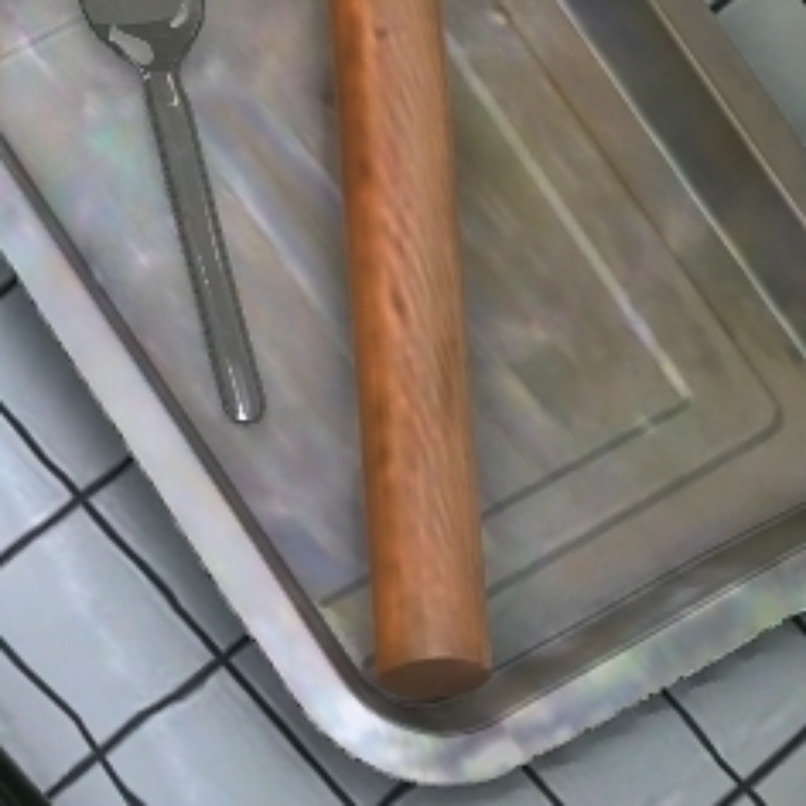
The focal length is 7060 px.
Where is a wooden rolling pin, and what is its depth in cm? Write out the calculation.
Position in the image: (367, 59)
Edges: (355, 351), (467, 342)
Size in pixels = √((467 − 355)² + (351 − 342)²) = 112 px
Physical size ≈ 2.5 cm
Distance = focal length × physical size ÷ size in pixels = 7060 × 2.5 ÷ 112 = 157.6 cm
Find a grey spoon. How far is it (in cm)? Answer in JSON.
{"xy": [151, 56], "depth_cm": 158.3}
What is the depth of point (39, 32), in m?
1.58
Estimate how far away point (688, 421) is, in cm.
158.5
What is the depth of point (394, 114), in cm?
156.9
